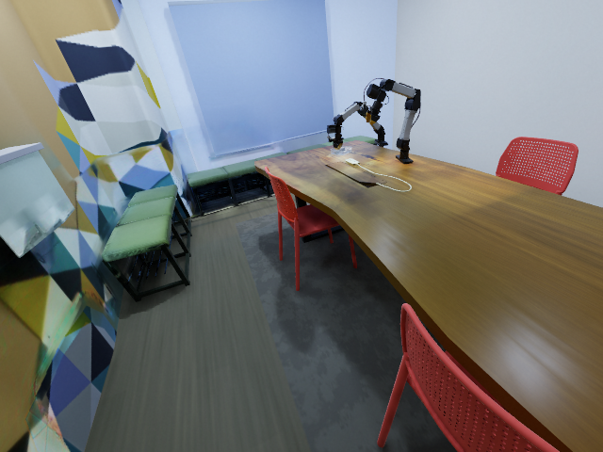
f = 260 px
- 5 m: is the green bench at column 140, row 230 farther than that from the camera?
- no
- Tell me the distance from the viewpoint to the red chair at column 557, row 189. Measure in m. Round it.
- 1.5 m
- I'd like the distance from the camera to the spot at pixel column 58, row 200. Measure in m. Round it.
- 1.5 m
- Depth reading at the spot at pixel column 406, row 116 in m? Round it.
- 1.7 m
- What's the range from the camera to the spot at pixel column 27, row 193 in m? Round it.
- 1.3 m
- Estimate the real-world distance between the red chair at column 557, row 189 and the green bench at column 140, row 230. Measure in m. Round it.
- 2.9 m
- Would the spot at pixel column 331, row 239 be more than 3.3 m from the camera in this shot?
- no
